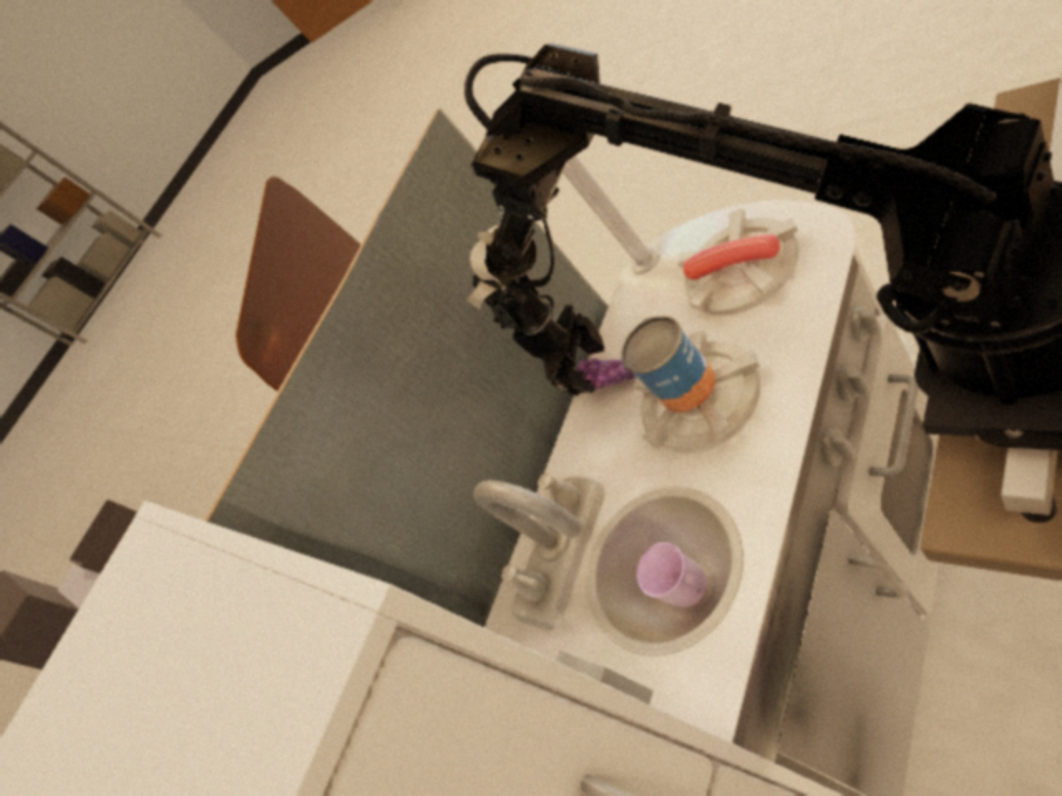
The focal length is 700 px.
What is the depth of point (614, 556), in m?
0.71
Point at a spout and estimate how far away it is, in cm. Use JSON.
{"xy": [488, 496], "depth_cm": 60.4}
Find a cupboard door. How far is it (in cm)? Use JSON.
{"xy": [867, 665], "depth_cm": 71.7}
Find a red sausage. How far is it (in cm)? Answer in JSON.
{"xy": [720, 254], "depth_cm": 75.4}
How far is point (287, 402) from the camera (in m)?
0.62
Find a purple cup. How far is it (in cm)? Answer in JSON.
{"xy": [656, 569], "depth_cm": 68.5}
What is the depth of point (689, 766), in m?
0.46
